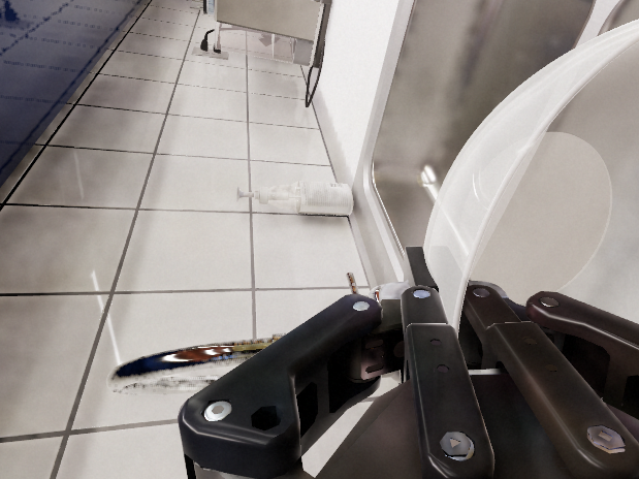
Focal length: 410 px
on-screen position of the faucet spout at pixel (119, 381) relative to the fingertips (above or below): below
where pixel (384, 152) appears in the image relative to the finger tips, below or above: above
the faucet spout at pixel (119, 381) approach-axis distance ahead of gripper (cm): 10.7
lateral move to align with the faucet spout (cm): left 20.1
